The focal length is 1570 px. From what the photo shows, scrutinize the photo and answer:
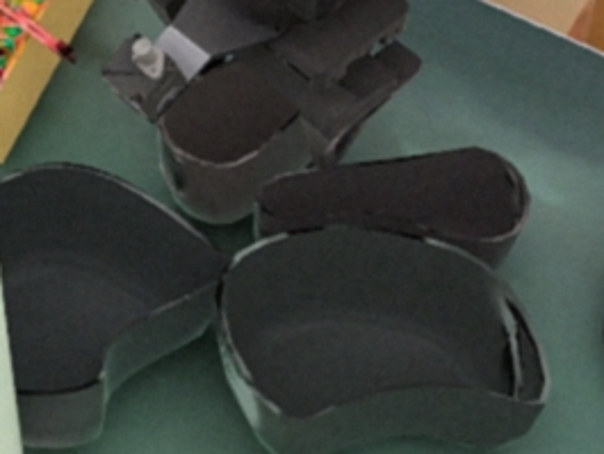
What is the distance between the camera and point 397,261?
0.77 m

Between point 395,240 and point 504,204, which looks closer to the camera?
point 395,240

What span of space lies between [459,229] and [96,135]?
200 mm

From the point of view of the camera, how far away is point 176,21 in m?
0.71

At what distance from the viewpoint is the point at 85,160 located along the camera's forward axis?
33.24 inches

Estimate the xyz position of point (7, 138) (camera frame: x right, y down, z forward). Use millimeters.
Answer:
(-151, -45, 834)

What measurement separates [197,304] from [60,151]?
15.2 cm

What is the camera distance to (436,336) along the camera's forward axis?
2.592 ft

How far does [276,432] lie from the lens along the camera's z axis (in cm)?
70.1

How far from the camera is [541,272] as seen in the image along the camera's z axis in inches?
32.62

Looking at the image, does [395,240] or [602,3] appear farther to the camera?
[602,3]

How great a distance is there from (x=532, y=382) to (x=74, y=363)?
0.22 m

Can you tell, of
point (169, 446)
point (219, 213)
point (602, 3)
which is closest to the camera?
point (169, 446)

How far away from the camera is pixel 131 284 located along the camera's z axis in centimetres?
79.2

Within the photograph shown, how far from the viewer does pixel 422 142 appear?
2.864ft

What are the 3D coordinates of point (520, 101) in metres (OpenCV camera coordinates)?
(0.125, -0.072, 0.898)

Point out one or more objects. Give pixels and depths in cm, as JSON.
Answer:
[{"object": "black open housing", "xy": [441, 357], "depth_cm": 78.8}]

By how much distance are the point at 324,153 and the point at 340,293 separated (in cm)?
7.2
